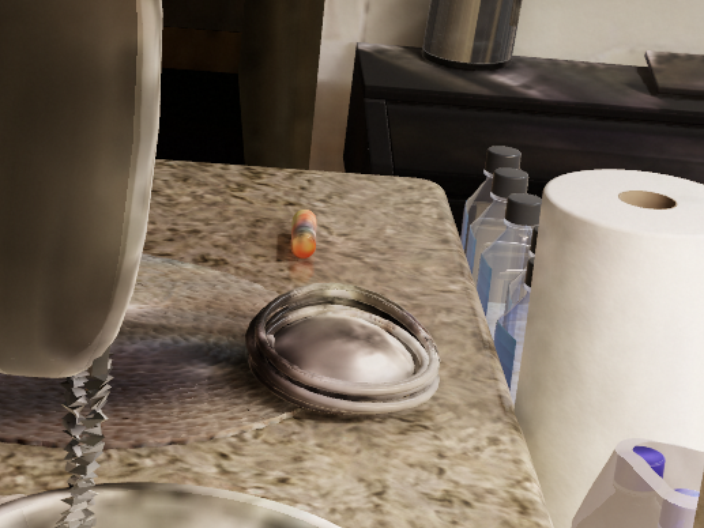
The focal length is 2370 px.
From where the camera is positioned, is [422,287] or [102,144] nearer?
[102,144]

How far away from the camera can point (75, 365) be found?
0.974 m

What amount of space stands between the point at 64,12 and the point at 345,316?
850mm

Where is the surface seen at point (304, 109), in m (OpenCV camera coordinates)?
(-0.073, -0.237, 3.632)

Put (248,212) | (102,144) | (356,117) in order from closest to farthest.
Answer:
(102,144) → (248,212) → (356,117)

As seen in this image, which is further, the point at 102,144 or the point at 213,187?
the point at 213,187

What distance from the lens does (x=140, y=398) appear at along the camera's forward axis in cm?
165.7

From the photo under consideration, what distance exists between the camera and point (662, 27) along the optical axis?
11.109 ft

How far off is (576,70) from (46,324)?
2410 millimetres

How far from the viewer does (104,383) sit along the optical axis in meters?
0.987

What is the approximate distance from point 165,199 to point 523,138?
1.101 meters

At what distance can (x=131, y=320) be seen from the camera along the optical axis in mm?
1793

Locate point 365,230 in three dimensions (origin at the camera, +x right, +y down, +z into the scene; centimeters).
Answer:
(1.2, -2.9, 205.5)

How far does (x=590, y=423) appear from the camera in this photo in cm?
165.2

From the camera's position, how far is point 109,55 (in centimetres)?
92.2

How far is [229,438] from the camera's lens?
161.8 centimetres

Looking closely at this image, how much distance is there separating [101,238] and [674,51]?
2.532 meters

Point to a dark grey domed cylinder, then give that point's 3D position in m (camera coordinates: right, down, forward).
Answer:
[466,33], at (0.156, -0.314, 3.227)
